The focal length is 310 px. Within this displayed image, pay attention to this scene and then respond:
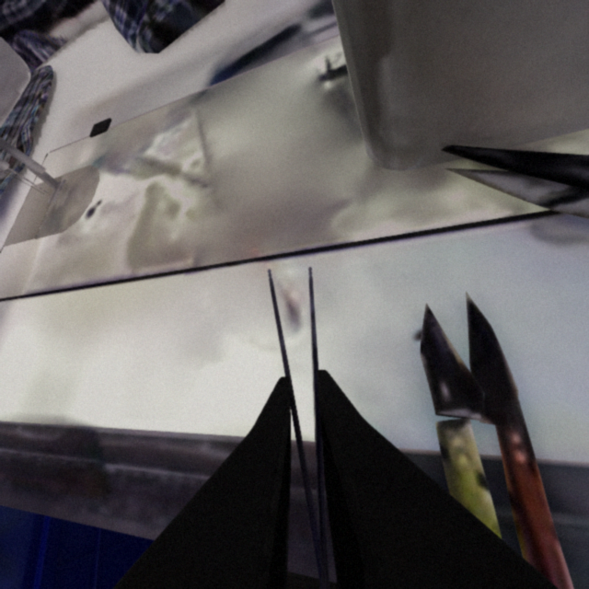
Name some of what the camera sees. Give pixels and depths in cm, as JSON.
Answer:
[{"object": "scissors", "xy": [521, 180], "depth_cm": 12.8}, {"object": "tweezers", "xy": [323, 548], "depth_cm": 7.7}]

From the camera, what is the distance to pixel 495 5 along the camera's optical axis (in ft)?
0.309

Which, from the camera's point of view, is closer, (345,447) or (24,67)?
(345,447)

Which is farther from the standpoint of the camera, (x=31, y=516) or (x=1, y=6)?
(x=31, y=516)

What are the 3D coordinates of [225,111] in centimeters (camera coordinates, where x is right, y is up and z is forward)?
(-5.5, 14.4, 24.3)

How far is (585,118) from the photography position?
0.422ft

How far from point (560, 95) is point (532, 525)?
0.151m

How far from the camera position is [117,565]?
671 millimetres

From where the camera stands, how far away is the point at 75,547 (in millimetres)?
610

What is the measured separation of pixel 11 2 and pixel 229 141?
52.4cm

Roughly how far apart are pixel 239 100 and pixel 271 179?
96 mm

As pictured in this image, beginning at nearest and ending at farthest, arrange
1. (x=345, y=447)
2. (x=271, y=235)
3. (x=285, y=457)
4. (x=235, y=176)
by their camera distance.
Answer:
(x=345, y=447) → (x=285, y=457) → (x=271, y=235) → (x=235, y=176)

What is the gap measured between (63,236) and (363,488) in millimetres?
308

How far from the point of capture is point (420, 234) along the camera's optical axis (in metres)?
0.143

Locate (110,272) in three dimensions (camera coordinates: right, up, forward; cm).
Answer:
(-13.0, 1.5, 21.9)

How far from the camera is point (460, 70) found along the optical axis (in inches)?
4.41

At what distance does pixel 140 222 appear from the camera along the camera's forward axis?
22.9 cm

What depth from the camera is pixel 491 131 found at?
13.5 centimetres
